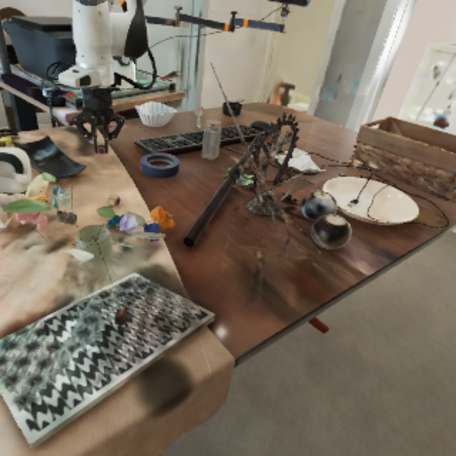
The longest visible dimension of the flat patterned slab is 259 mm.
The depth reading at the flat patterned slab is 421 mm.
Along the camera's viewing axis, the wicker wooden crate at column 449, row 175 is 919 mm out.
